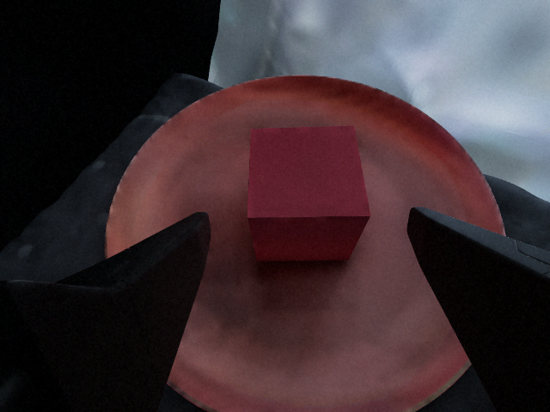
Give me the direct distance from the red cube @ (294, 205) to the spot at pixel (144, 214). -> Approx. 9.6 cm
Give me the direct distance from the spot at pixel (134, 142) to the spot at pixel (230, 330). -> Approx. 14.8 cm
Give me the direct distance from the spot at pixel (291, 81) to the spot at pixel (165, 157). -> Approx. 9.8 cm
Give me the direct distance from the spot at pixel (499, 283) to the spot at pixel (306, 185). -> Approx. 7.7 cm
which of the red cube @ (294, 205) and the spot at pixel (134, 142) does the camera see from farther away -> The spot at pixel (134, 142)
